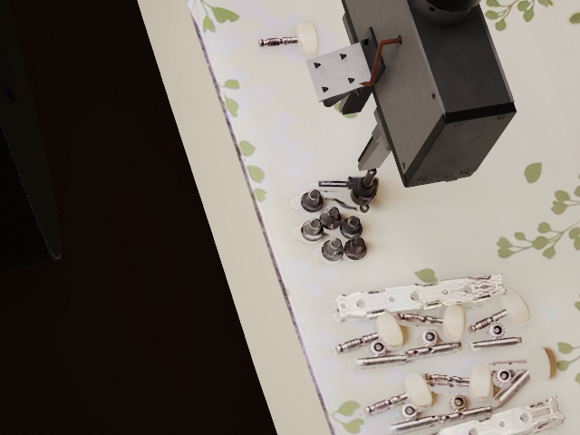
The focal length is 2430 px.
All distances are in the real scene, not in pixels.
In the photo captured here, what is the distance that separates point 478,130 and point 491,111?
17mm

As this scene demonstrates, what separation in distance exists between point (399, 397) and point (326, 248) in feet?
0.351

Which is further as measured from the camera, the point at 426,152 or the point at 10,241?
the point at 10,241

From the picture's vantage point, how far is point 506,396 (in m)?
1.510

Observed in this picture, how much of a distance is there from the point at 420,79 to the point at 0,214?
75.3 centimetres

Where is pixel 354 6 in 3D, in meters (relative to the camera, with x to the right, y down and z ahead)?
(0.038, -0.123, 1.418)

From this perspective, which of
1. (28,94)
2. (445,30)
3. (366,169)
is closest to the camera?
(445,30)

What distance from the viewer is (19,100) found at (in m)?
2.162

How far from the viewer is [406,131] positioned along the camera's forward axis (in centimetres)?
137.6

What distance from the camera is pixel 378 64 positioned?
4.520 ft

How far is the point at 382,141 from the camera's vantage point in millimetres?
1457

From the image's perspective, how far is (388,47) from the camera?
138.0 centimetres

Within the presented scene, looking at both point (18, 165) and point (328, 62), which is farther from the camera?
point (18, 165)

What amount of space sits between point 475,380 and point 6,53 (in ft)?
2.589

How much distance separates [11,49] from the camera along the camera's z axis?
220.9cm

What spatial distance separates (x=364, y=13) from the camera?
55.31 inches

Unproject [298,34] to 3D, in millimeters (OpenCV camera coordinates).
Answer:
(6, -120, 1589)
